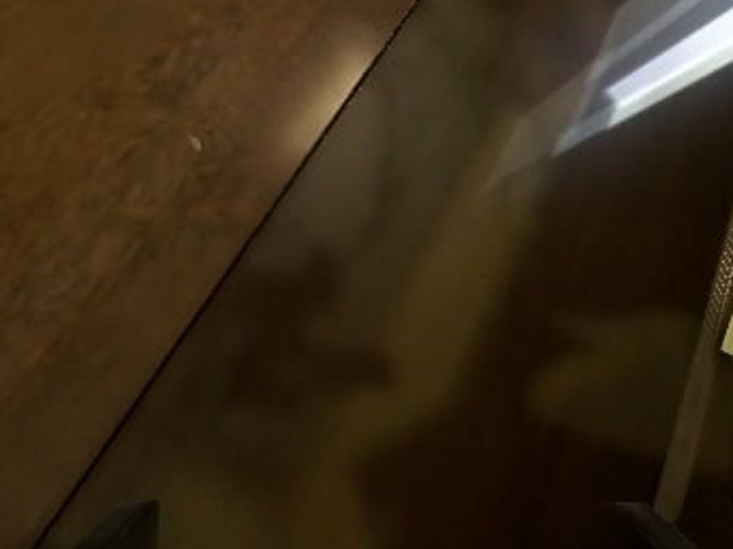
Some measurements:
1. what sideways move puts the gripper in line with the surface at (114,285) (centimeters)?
left 10.2 centimeters
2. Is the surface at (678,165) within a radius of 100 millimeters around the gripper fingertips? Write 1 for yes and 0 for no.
0
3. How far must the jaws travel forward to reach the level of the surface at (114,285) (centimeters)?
5.2 centimeters
